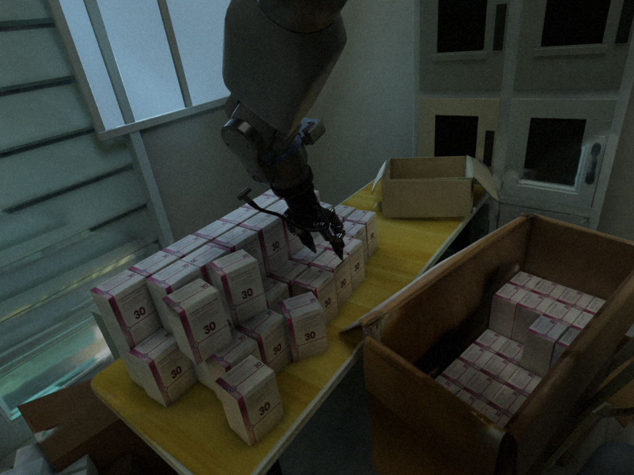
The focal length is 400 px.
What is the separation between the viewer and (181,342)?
1.876 ft

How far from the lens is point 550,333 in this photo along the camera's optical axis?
75.5 centimetres

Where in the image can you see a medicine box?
[241, 274]

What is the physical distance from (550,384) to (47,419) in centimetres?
102.3

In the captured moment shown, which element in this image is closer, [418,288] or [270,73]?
[270,73]

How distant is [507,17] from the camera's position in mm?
1017

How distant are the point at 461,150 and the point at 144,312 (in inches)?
39.79

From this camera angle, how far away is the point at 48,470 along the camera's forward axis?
2.689ft

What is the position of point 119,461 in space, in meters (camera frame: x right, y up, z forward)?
(-0.450, -0.510, 0.917)

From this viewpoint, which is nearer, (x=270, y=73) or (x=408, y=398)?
(x=270, y=73)

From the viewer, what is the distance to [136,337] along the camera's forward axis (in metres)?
0.61

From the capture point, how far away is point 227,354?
575 millimetres

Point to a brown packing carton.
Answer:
(428, 467)

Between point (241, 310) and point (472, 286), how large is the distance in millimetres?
465

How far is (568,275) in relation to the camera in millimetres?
864

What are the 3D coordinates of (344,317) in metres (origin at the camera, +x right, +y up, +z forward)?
(0.052, -0.152, 0.761)

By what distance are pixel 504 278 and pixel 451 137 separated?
0.52 meters

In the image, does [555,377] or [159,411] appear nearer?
[555,377]

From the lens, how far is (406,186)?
1072mm
